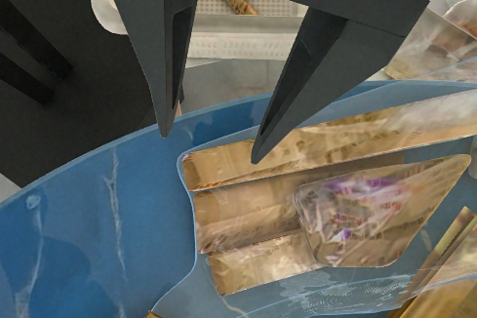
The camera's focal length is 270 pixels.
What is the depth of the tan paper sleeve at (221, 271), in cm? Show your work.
Real span ≈ 3.6 cm
Edges: (216, 251), (228, 294)
Apparent span = √((228 − 216)² + (294 − 251)²) = 45 px
Distance from the camera = focal length × real span / apparent span = 270 × 3.6 / 45 = 21.6 cm
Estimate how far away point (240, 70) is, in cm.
104.6
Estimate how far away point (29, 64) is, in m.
0.794
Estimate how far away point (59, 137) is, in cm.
77.3
